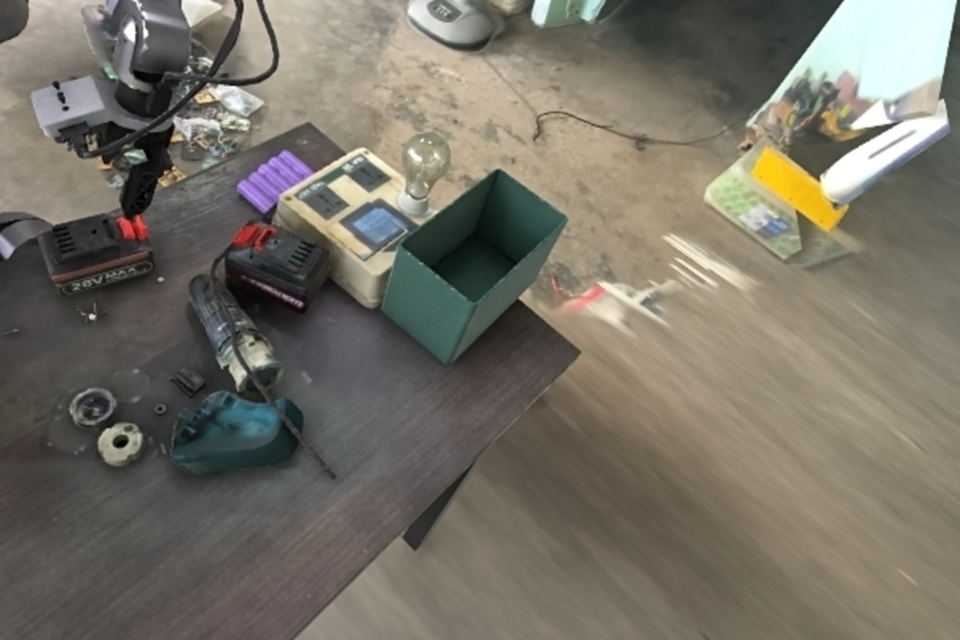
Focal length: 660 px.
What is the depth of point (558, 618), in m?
1.372
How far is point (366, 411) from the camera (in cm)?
73.3
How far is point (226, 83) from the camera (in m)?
0.583
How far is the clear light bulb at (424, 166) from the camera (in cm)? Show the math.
True size ≈ 5.5 cm
Edge pixels: (402, 166), (448, 166)
Size in pixels = 448 - 402 = 46 px
Distance = focal length × true size / size in pixels = 660 × 5.5 / 46 = 78.9 cm
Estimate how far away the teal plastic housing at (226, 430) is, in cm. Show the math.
True size ≈ 11.0 cm
Edge pixels: (173, 435), (286, 425)
Size in pixels = √((286 - 173)² + (435 - 425)²) = 113 px
Distance = focal length × true size / size in pixels = 660 × 11.0 / 113 = 64.2 cm
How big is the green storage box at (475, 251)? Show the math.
True size ≈ 23.3 cm
Edge pixels: (401, 326), (534, 193)
Size in pixels = √((534 - 401)² + (326 - 193)²) = 188 px
